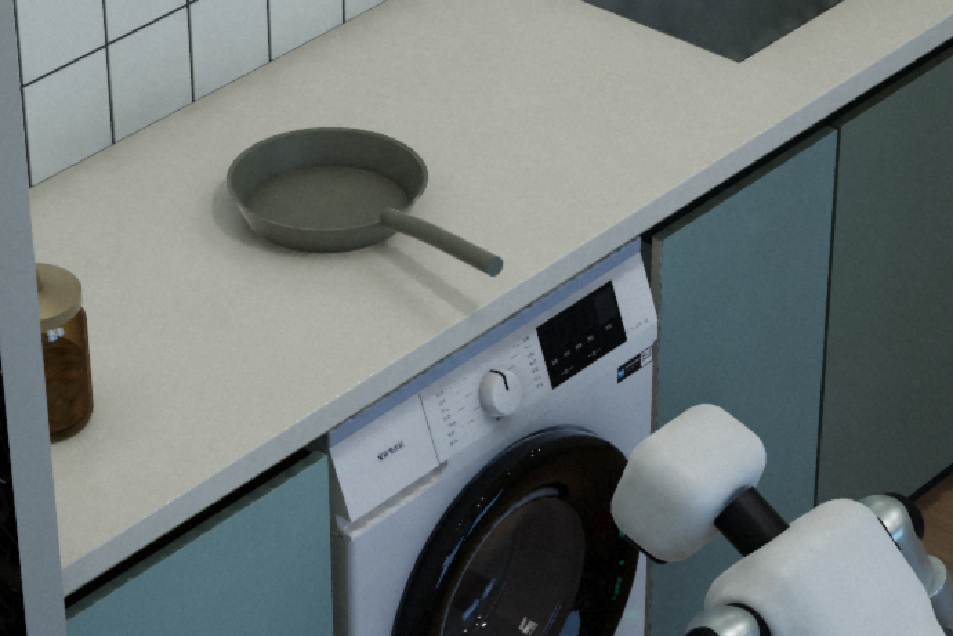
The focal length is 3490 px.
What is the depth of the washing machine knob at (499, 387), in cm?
430.7
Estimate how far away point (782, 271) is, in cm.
481.5
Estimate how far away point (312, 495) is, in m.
4.15
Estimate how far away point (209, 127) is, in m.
4.61
